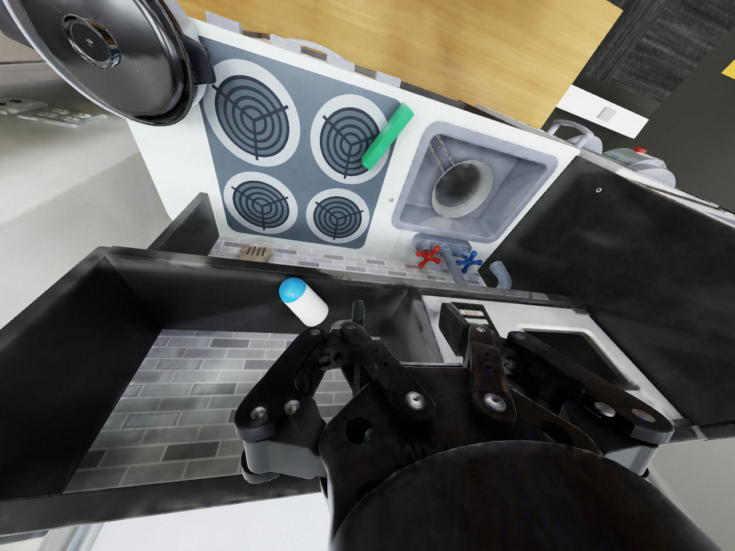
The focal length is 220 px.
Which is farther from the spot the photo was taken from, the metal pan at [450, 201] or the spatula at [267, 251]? metal pan
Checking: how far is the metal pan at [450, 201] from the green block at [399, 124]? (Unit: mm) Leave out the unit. 248
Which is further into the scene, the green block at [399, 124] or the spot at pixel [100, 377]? green block at [399, 124]
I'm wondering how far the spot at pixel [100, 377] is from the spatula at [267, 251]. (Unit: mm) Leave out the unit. 259
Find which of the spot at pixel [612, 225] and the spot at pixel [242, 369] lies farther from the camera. spot at pixel [612, 225]
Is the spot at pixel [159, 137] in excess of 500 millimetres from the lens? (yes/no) No.
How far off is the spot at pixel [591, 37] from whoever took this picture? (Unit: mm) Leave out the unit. 651
